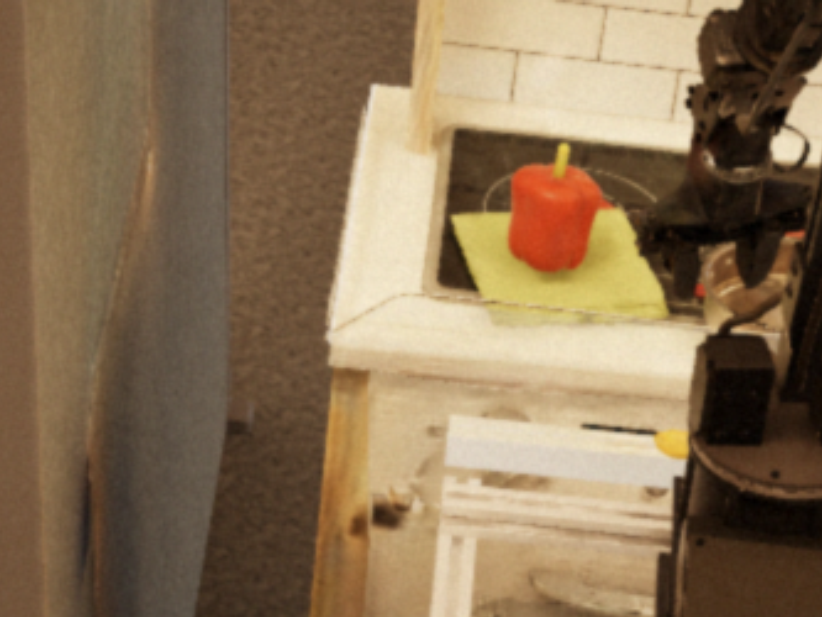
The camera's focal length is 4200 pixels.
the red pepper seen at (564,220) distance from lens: 2.4 m
